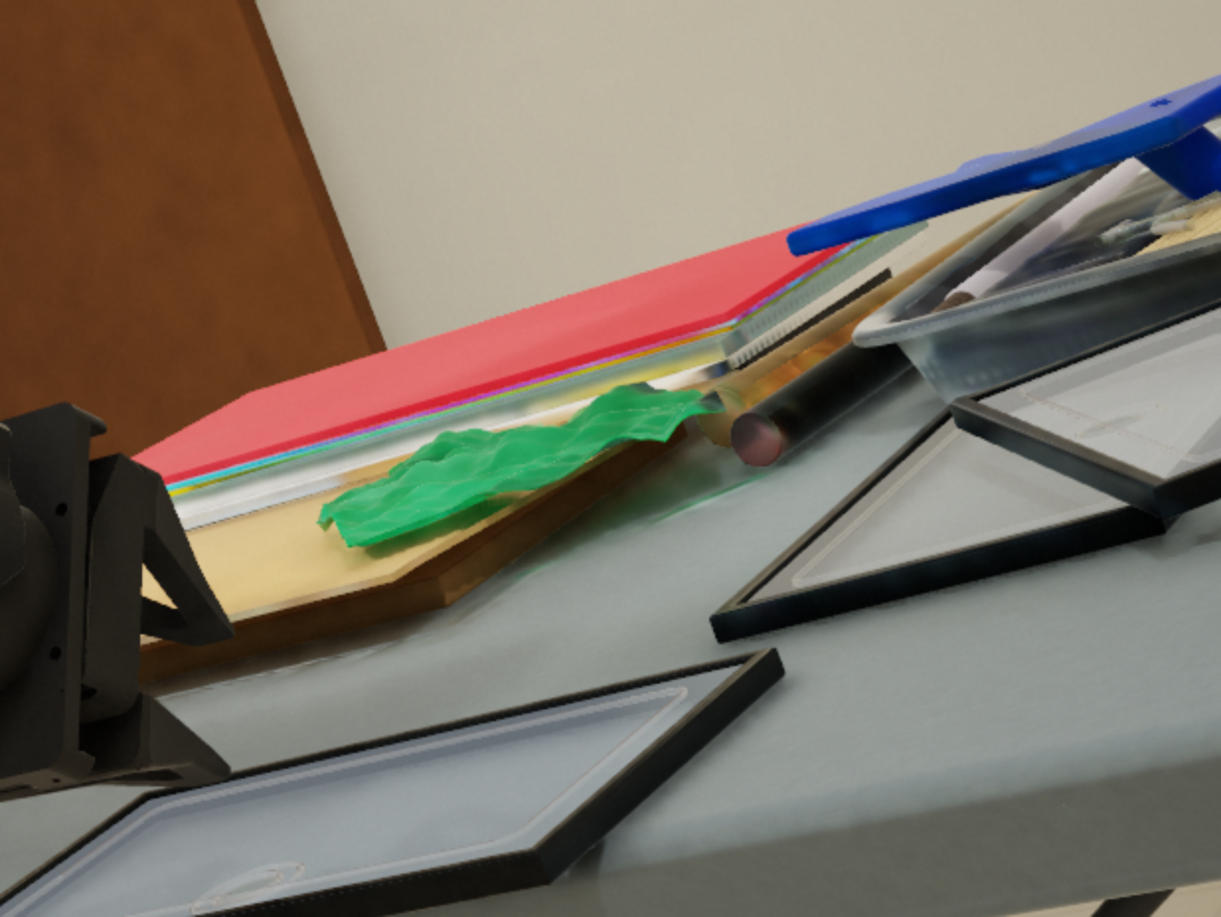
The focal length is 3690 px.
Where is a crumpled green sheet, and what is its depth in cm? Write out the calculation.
Pixel: (494, 467)
Edge pixels: (318, 518), (698, 391)
Size in the image = √((698 − 318)² + (518 − 391)²) = 401 px
True size ≈ 15.6 cm
Depth = focal length × true size ÷ size in the image = 3690 × 15.6 ÷ 401 = 143.6 cm
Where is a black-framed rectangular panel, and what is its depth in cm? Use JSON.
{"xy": [475, 811], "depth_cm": 100.9}
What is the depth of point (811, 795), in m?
0.93
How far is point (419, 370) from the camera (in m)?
1.74
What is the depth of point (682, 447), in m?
1.49
